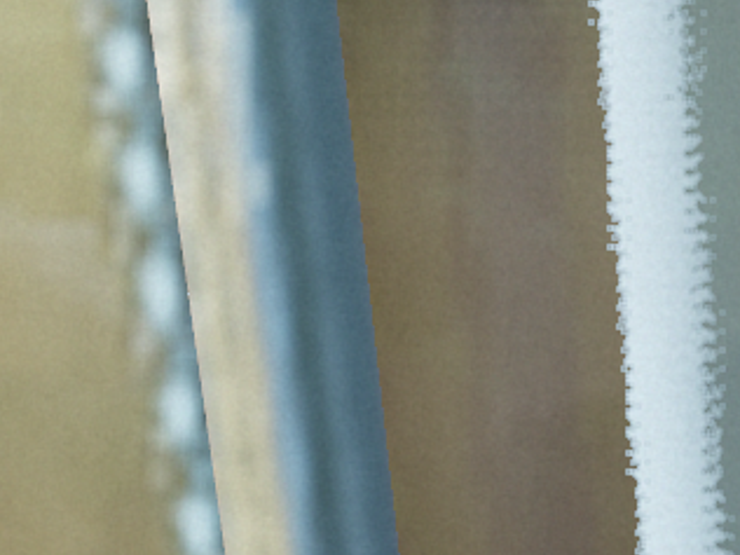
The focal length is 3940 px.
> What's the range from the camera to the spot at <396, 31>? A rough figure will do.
The spot at <396, 31> sits about 35 centimetres away.
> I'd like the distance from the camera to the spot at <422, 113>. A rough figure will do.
It's 35 centimetres away.
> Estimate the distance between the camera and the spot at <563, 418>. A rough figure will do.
The spot at <563, 418> sits about 36 centimetres away.
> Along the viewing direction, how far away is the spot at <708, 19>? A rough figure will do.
It's about 32 centimetres away.
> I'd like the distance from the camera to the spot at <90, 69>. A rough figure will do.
The camera is 37 centimetres from the spot at <90, 69>.
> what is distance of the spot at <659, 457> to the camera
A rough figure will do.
It's about 35 centimetres away.
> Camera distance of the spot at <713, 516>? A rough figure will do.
Close to 35 centimetres.
